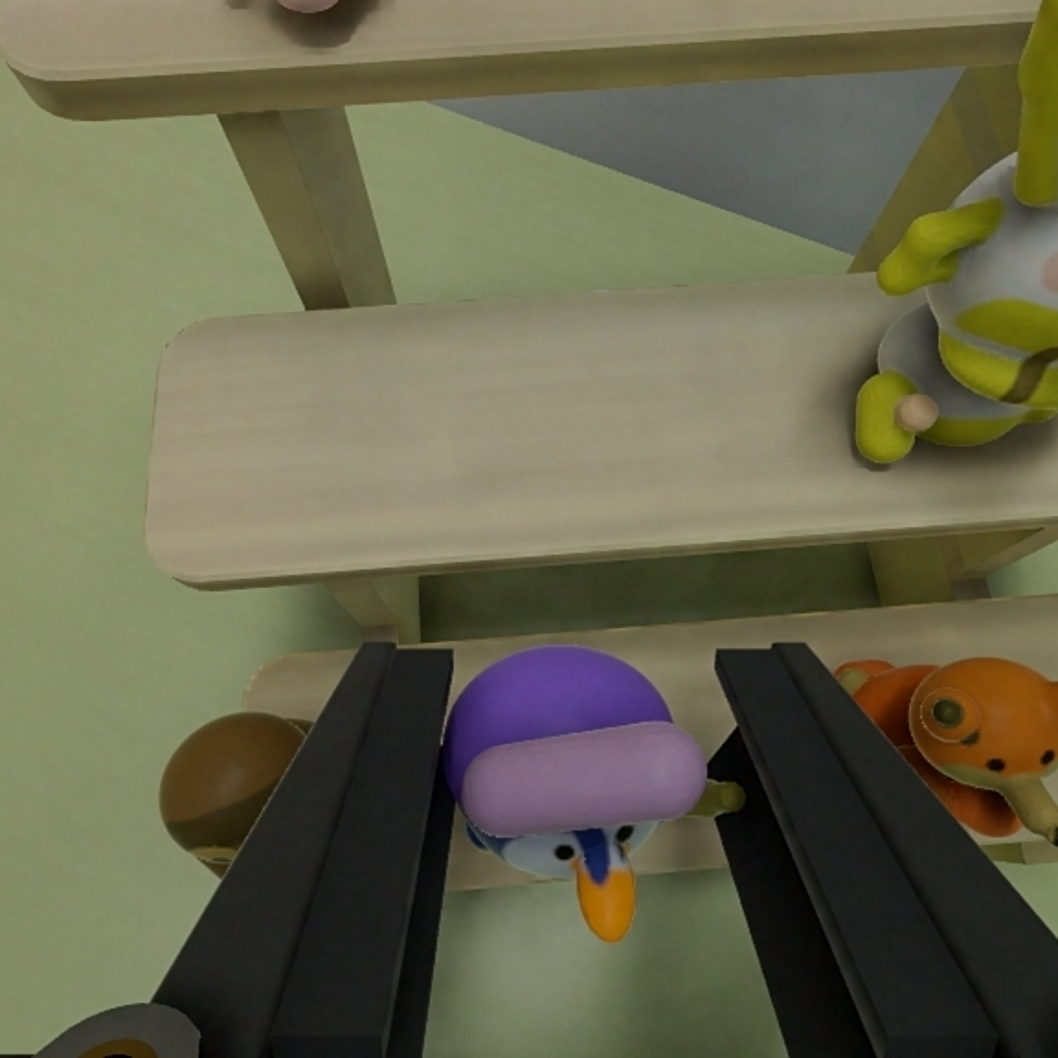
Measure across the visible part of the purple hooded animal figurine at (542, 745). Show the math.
Physical span ≈ 3.0 cm
Endpoints: (471, 681), (646, 839)
Apparent span = √((646 - 471)² + (839 - 681)²) = 236 px
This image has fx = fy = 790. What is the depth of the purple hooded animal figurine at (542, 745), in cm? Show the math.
Depth = focal length · physical span / apparent span = 790 · 3.0 / 236 = 10.0 cm
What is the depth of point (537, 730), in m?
0.10
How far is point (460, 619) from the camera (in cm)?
22.7
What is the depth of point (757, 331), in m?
0.15
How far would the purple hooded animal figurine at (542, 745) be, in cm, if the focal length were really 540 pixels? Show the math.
Depth = focal length · physical span / apparent span = 540 · 3.0 / 236 = 6.9 cm
